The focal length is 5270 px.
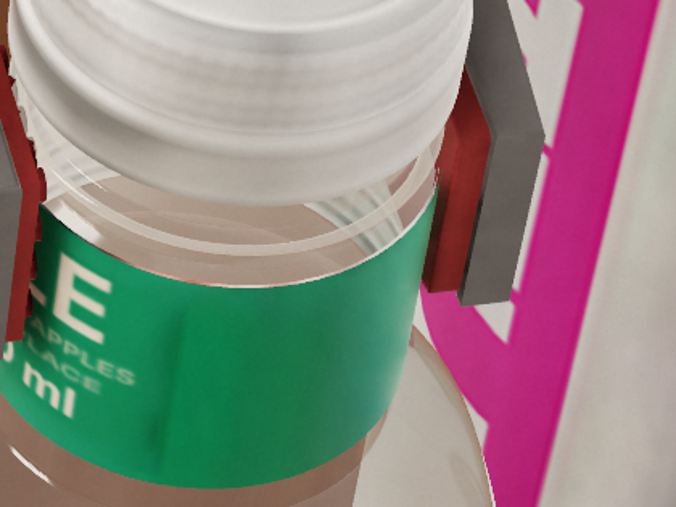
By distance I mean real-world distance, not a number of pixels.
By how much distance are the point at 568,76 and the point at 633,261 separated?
0.03m

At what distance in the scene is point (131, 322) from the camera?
473mm

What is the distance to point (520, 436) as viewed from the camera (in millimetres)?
723

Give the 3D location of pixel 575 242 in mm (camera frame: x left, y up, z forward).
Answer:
(-31, 1, 694)

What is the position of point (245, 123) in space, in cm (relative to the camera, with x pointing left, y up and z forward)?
(0.8, 1.1, 45.4)

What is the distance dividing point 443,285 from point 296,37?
0.05 m

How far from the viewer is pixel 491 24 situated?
485 millimetres

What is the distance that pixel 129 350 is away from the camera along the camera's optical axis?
0.48 m

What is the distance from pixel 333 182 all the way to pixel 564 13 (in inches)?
8.47

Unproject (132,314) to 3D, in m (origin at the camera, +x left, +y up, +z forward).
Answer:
(0.018, -0.005, 0.472)

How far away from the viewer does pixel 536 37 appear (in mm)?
680

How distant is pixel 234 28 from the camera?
448 mm

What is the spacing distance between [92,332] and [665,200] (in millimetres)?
216

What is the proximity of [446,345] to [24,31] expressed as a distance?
0.27m

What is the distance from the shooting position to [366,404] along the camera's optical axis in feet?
1.61

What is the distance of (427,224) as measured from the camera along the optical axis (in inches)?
18.96

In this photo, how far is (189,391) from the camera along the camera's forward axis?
478mm

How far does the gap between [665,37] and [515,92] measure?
186mm
